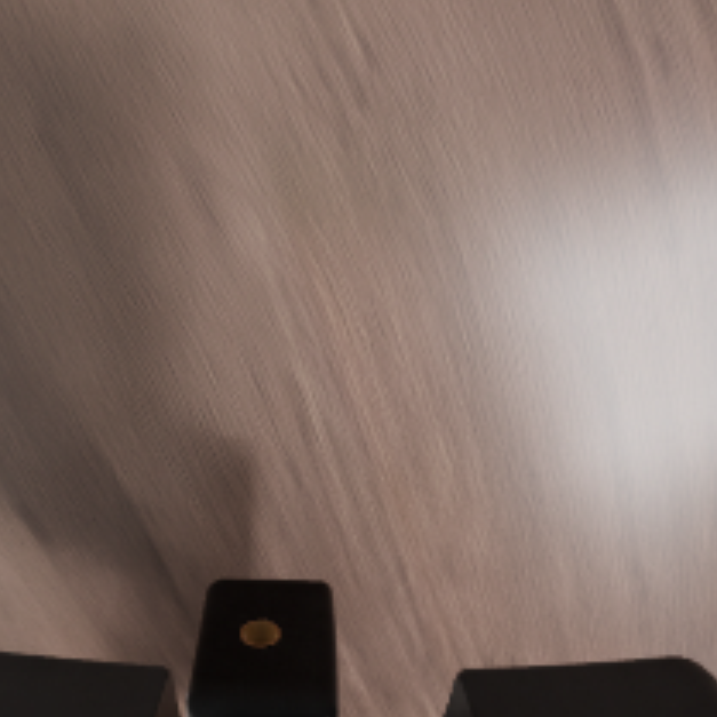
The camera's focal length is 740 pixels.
(1) Please identify which of the point at (382,358) and the black bracket at (248,636) is nearest the camera.
Solution: The black bracket at (248,636).
(2) Distance from the point at (382,358) to the black bracket at (248,636)?
Solution: 0.060m.
(3) Tell me the distance from the viewpoint to the point at (60,478).
Solution: 0.159m.
(4) what's the real distance the point at (142,554) to the point at (375,447)
Solution: 0.063m.
(5) More than 0.08m between the camera and the point at (142,554)?
Solution: Yes.
